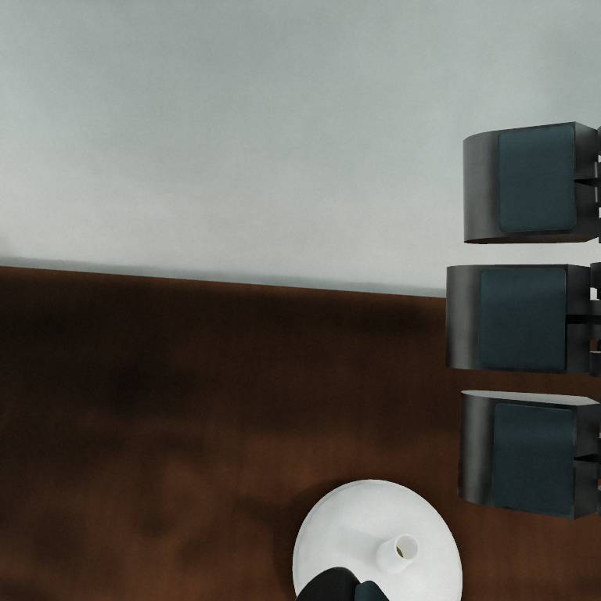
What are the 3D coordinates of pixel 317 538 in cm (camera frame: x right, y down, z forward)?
(0.8, 11.1, 25.9)

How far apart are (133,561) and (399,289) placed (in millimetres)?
224

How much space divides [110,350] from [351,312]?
148mm

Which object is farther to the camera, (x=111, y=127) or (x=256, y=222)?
(x=256, y=222)

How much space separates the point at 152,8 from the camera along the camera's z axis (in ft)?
0.70

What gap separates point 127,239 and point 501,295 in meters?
0.27

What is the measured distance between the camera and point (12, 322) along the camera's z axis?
338mm

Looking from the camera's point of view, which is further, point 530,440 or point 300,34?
point 300,34

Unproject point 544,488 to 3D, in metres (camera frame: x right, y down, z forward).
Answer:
(0.052, 0.040, 0.118)

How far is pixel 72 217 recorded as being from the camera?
32.8 centimetres

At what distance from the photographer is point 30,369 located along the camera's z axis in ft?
1.06

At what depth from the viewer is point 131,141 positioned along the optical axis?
272mm

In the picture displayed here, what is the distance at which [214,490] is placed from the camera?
0.29 meters

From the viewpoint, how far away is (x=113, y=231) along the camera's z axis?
337 millimetres

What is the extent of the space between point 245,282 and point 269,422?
0.351ft

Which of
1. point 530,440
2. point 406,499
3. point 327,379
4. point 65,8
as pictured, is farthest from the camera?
point 327,379

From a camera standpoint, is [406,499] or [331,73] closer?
[331,73]

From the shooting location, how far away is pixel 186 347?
0.33 meters

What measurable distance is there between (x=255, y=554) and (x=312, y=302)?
149 mm

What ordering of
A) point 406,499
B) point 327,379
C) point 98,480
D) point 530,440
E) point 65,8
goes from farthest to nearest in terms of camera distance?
1. point 327,379
2. point 98,480
3. point 406,499
4. point 65,8
5. point 530,440

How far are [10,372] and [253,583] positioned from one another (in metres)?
0.18

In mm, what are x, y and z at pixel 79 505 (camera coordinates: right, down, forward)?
(-114, 106, 285)

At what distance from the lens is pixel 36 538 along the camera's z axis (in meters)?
0.28
